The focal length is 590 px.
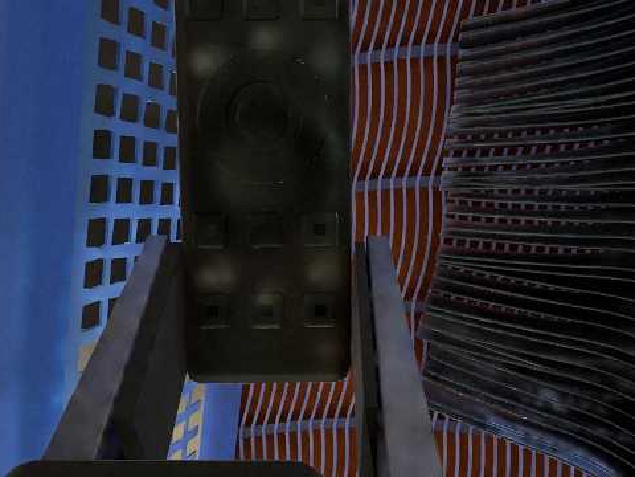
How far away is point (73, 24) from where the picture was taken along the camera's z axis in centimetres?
17.6

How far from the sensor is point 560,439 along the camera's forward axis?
0.251 metres

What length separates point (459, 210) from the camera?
24.7 cm

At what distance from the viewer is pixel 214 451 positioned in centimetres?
29.9

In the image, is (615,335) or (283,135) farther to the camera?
(615,335)

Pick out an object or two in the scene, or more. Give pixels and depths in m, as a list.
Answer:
- blue basket [20, 102]: 0.168 m
- black remote control [233, 175]: 0.112 m

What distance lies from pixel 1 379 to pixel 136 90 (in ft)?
0.344

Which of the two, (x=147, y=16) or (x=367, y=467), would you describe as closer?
(x=367, y=467)

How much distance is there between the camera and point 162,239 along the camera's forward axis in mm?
116

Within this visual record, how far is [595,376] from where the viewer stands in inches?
9.50

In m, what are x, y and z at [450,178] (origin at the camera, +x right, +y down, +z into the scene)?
(0.056, -0.025, 0.245)

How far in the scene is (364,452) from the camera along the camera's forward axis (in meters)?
0.091

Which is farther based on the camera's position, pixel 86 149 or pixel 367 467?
pixel 86 149

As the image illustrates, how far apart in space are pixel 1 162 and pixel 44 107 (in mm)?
20

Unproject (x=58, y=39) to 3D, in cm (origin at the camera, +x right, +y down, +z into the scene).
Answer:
(-7.6, -5.8, 17.2)

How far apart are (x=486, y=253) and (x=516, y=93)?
7.2 centimetres

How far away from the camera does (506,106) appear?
0.237m

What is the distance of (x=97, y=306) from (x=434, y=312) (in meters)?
0.733
